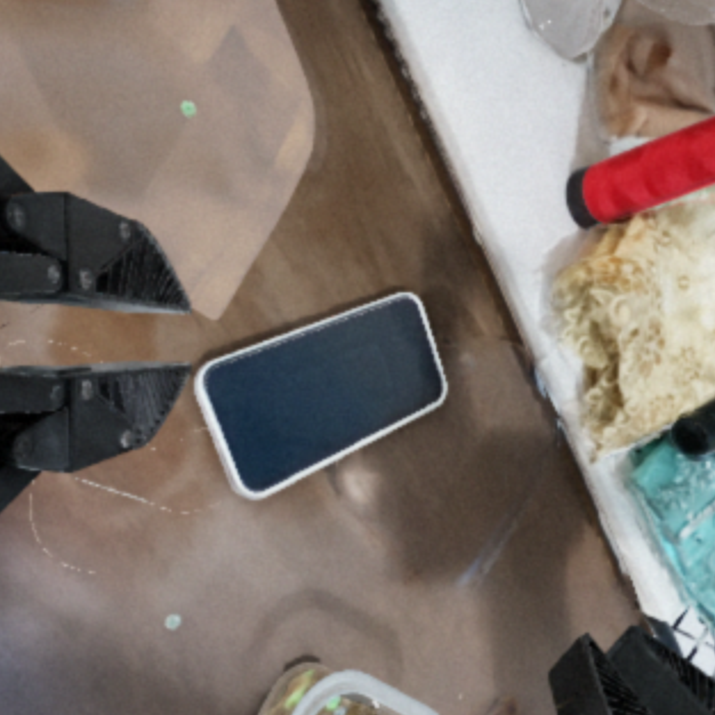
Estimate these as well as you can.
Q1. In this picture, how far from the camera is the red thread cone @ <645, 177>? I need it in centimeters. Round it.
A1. 34

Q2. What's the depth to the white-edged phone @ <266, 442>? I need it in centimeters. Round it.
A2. 28

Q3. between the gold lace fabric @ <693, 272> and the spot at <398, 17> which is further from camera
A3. gold lace fabric @ <693, 272>

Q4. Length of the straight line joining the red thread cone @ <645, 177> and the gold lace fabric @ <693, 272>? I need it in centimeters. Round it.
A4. 9

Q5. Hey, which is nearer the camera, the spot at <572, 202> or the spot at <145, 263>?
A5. spot at <145, 263>

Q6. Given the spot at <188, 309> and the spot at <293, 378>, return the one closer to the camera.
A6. spot at <188, 309>

